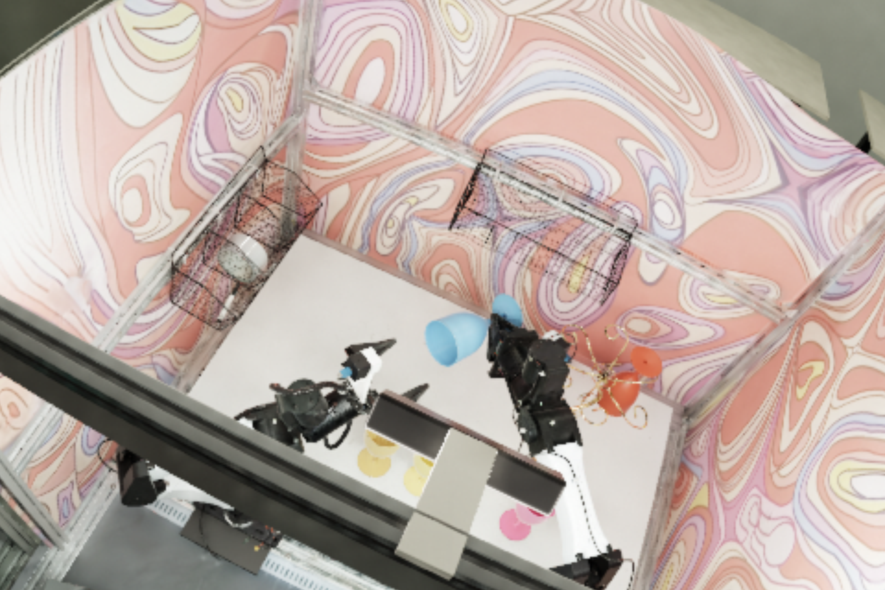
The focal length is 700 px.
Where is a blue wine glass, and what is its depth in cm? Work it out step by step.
Position in the image: (447, 338)
Edges: (428, 350), (486, 319)
Size in the image = √((486 - 428)² + (350 - 319)²) = 66 px
Physical size ≈ 11.2 cm
Depth = focal length · physical size / size in the image = 700 · 11.2 / 66 = 118.8 cm
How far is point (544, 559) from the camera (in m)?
1.469
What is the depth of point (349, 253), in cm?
183.9
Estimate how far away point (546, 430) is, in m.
1.043
